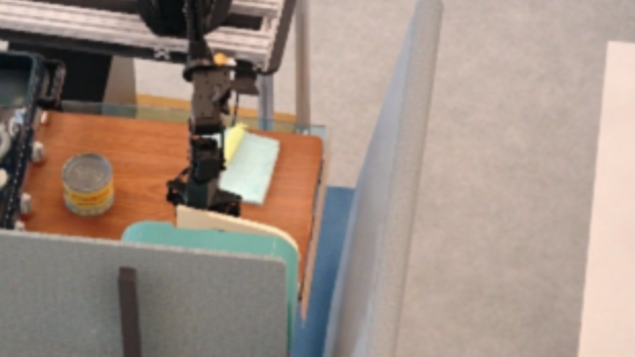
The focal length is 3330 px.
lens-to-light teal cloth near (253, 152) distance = 4.52 m
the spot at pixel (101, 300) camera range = 4.20 m
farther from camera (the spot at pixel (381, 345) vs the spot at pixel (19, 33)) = The spot at pixel (19, 33)
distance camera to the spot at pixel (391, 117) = 4.42 m
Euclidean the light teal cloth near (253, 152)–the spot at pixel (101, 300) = 0.42 m
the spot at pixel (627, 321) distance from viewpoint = 4.31 m
